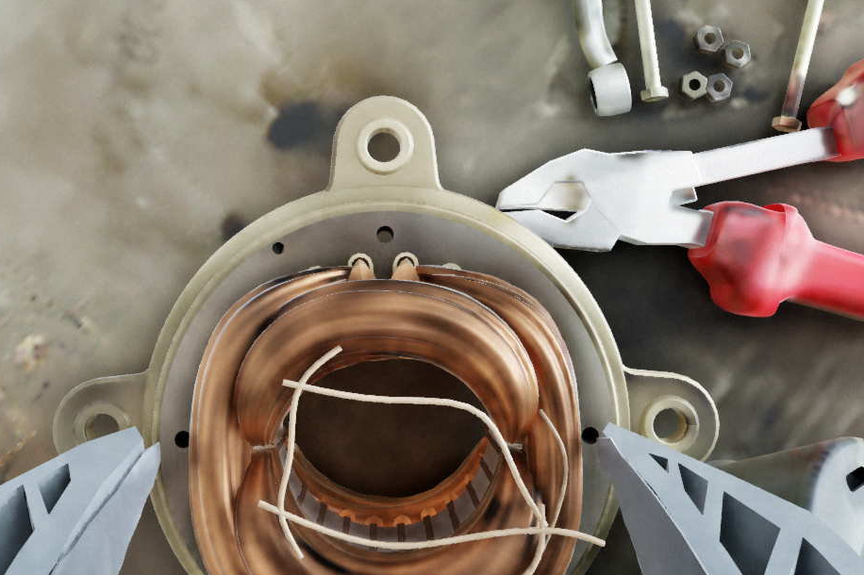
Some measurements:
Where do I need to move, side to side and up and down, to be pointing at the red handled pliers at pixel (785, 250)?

Right 9.2 cm, up 1.5 cm.

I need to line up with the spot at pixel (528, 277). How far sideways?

Right 3.0 cm.

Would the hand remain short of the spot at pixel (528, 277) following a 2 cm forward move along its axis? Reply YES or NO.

YES.

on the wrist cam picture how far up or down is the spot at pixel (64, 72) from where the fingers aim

Up 4.6 cm.

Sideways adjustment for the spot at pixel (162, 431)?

Left 4.2 cm.

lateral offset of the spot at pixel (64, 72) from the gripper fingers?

Left 7.8 cm.

